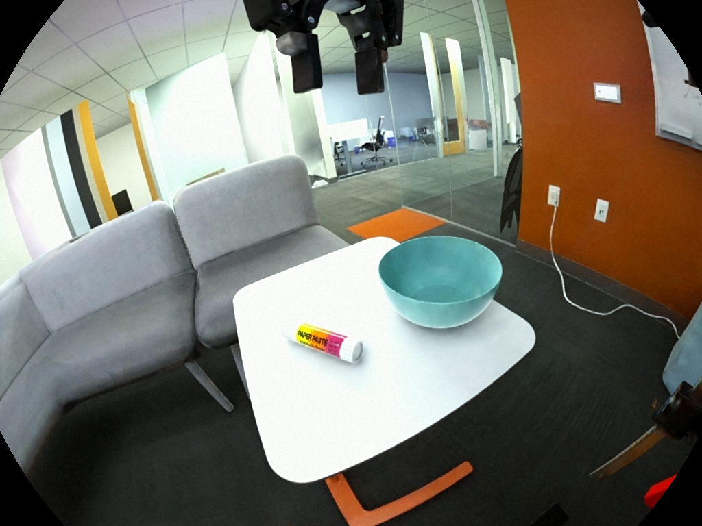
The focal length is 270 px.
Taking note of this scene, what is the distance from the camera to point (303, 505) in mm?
568

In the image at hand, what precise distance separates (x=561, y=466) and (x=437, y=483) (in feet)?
1.37

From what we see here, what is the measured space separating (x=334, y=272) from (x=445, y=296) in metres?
0.21

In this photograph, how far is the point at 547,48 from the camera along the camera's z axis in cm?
80.5

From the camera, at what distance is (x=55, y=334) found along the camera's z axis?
78.5 centimetres

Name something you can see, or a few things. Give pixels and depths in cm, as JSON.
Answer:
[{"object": "teal bowl", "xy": [438, 289], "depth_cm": 40.1}]

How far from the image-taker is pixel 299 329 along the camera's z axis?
336mm

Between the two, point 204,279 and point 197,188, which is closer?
point 204,279

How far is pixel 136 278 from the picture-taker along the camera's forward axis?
1.04 m

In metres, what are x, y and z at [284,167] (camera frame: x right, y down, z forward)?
(-0.310, -0.448, 1.177)

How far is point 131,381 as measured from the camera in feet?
2.09

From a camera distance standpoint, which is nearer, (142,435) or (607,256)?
(142,435)

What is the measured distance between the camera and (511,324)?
0.31m

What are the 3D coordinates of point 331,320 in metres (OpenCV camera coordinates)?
(-0.029, 0.084, 0.387)

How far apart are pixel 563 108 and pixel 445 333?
1471mm

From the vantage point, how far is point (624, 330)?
795mm

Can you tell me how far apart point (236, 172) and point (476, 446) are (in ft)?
4.69

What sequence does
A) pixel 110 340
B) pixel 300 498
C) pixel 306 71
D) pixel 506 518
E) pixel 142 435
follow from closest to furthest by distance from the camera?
1. pixel 306 71
2. pixel 506 518
3. pixel 300 498
4. pixel 110 340
5. pixel 142 435
